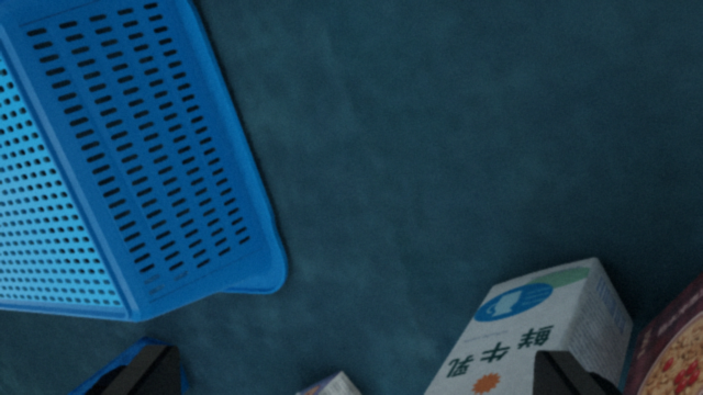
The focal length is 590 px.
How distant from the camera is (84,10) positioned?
1.103ft

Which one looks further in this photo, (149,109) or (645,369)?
(149,109)

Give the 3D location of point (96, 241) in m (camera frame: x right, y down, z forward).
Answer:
(-0.151, 0.026, 0.347)

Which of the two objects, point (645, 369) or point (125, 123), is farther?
point (125, 123)

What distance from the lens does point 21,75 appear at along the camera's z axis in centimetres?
31.9

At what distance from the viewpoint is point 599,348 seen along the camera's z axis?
25.9cm

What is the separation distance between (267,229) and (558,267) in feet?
0.664

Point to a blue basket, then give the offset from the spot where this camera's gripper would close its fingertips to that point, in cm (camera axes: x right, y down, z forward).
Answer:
[241, 264], offset (-7.8, 0.3, 26.2)

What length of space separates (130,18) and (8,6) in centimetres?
6.4

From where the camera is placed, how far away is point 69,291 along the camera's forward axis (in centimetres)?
40.1

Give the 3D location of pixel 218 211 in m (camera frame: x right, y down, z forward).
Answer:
(-0.090, 0.009, 0.394)

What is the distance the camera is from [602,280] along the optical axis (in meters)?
0.288

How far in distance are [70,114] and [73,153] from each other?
2.2cm

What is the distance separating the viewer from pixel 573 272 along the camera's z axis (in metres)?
0.290

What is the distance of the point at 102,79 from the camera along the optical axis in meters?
0.342

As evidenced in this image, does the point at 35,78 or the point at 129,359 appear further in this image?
the point at 129,359

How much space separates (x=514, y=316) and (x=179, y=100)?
0.793ft

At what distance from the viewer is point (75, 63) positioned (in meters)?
0.333
